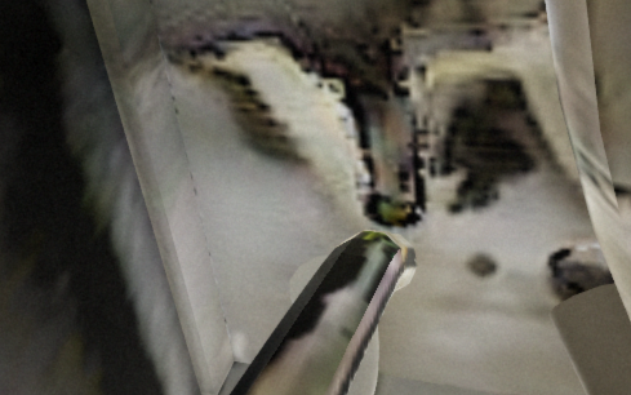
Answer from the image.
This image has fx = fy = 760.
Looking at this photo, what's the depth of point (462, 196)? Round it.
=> 11 centimetres or so.
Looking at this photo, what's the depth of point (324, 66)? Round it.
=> 10 centimetres or so.
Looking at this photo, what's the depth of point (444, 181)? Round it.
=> 11 centimetres or so.
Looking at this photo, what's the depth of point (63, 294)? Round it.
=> 10 centimetres or so.
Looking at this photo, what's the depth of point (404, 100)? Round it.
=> 10 centimetres or so.
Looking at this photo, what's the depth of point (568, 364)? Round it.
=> 13 centimetres or so.
